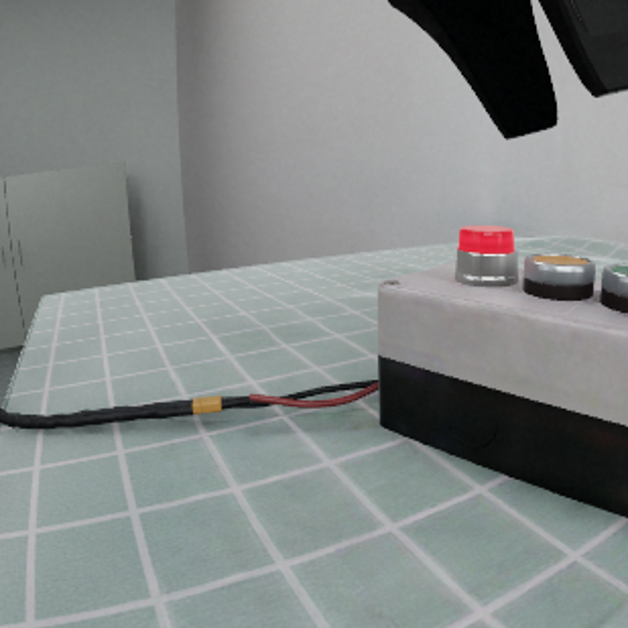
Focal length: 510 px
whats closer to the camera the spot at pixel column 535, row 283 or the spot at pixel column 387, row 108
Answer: spot at pixel column 535, row 283
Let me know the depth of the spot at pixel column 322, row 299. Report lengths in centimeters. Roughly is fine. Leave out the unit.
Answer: 43
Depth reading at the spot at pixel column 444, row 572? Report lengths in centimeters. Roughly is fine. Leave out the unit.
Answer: 13
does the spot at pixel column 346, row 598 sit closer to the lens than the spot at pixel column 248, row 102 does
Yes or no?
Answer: yes
